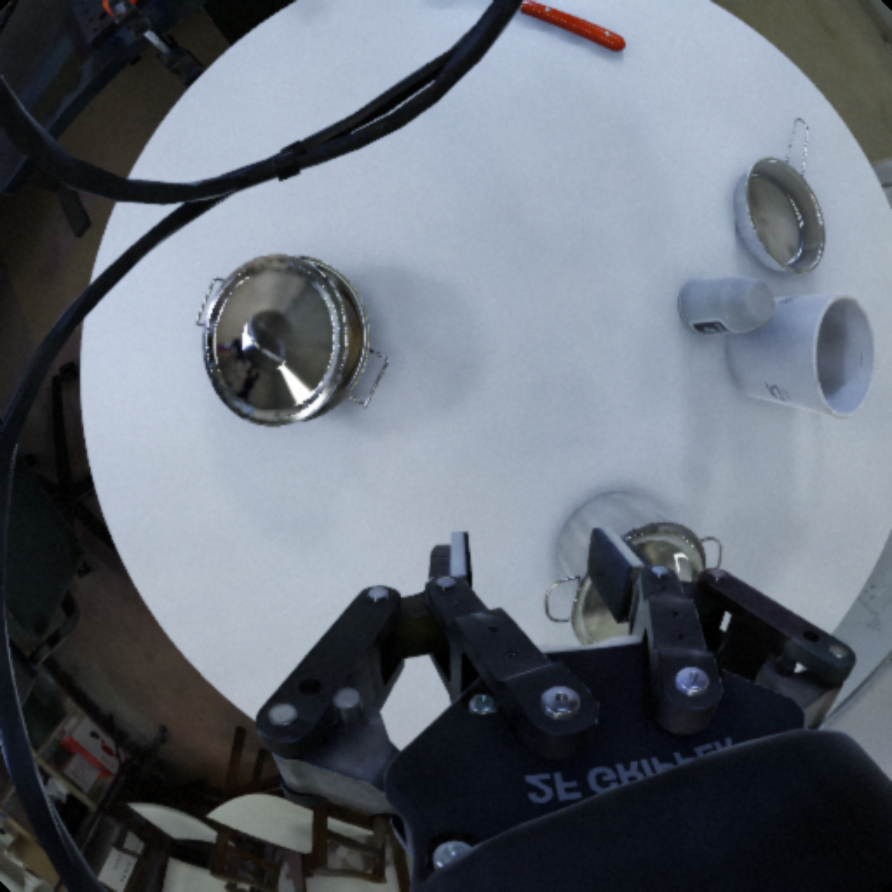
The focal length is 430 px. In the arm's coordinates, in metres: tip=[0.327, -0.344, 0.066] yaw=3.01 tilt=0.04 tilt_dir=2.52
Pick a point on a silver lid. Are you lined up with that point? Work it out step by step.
Silver lid: pixel (293, 312)
Going straight down, the gripper lands at: (487, 460)
Offset right in the picture ≈ -0.115 m
Offset up in the picture ≈ 0.099 m
Picture right, in the arm's axes = (cos(yaw), sin(yaw)) = (cos(3.01), sin(3.01)) = (-0.991, 0.131)
Picture up, in the arm's axes = (-sin(yaw), cos(yaw)) = (-0.131, -0.991)
Move = offset right × picture right + offset up × picture up = -0.115 × (-0.991, 0.131) + 0.099 × (-0.131, -0.991) = (0.101, -0.113) m
Target = tip + move = (0.327, -0.344) + (0.101, -0.113) = (0.428, -0.457) m
Length of the move = √(0.101² + (-0.113)²) = 0.152 m
Lined up (within 0.02 m)? 0.152 ≥ 0.02, so no
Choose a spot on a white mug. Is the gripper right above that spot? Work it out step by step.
White mug: pixel (824, 354)
Going straight down, the gripper lands at: (487, 460)
Offset right in the picture ≈ 0.264 m
Offset up in the picture ≈ 0.092 m
Picture right, in the arm's axes = (cos(yaw), sin(yaw)) = (cos(3.01), sin(3.01)) = (-0.991, 0.131)
Picture up, in the arm's axes = (-sin(yaw), cos(yaw)) = (-0.131, -0.991)
Move = offset right × picture right + offset up × picture up = 0.264 × (-0.991, 0.131) + 0.092 × (-0.131, -0.991) = (-0.274, -0.057) m
Target = tip + move = (0.327, -0.344) + (-0.274, -0.057) = (0.053, -0.401) m
Length of the move = √((-0.274)² + (-0.057)²) = 0.280 m
Lined up (within 0.02 m)? 0.280 ≥ 0.02, so no
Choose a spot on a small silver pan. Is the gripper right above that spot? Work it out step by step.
Small silver pan: pixel (790, 234)
Going straight down, the gripper lands at: (487, 460)
Offset right in the picture ≈ 0.269 m
Offset up in the picture ≈ 0.197 m
Picture right, in the arm's axes = (cos(yaw), sin(yaw)) = (cos(3.01), sin(3.01)) = (-0.991, 0.131)
Picture up, in the arm's axes = (-sin(yaw), cos(yaw)) = (-0.131, -0.991)
Move = offset right × picture right + offset up × picture up = 0.269 × (-0.991, 0.131) + 0.197 × (-0.131, -0.991) = (-0.292, -0.160) m
Target = tip + move = (0.327, -0.344) + (-0.292, -0.160) = (0.035, -0.504) m
Length of the move = √((-0.292)² + (-0.160)²) = 0.333 m
Lined up (within 0.02 m)? 0.333 ≥ 0.02, so no
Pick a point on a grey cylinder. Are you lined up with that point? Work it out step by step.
Grey cylinder: pixel (723, 295)
Going straight down, the gripper lands at: (487, 460)
Offset right in the picture ≈ 0.145 m
Offset up in the picture ≈ 0.119 m
Picture right, in the arm's axes = (cos(yaw), sin(yaw)) = (cos(3.01), sin(3.01)) = (-0.991, 0.131)
Picture up, in the arm's axes = (-sin(yaw), cos(yaw)) = (-0.131, -0.991)
Move = offset right × picture right + offset up × picture up = 0.145 × (-0.991, 0.131) + 0.119 × (-0.131, -0.991) = (-0.159, -0.099) m
Target = tip + move = (0.327, -0.344) + (-0.159, -0.099) = (0.168, -0.443) m
Length of the move = √((-0.159)² + (-0.099)²) = 0.187 m
Lined up (within 0.02 m)? 0.187 ≥ 0.02, so no
